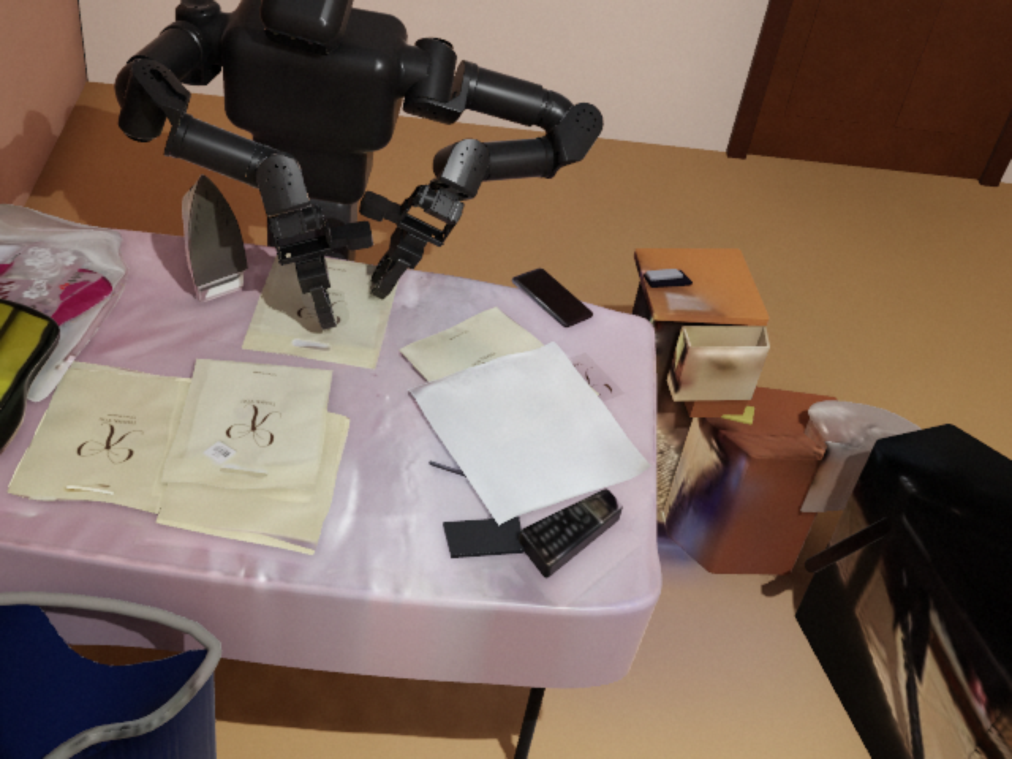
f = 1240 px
**the cream open container how wide
[1] 0.20 m [2] 0.09 m [3] 0.13 m [4] 0.06 m**
[1] 0.20 m

**what is distance of the white paper sheet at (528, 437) to the camera
[1] 2.24 m [2] 3.41 m**
[1] 2.24 m

**Of the cream open container and the flat black slab at (476, 538), which has the smaller depth?
[1] the flat black slab [2] the cream open container**
[1] the flat black slab

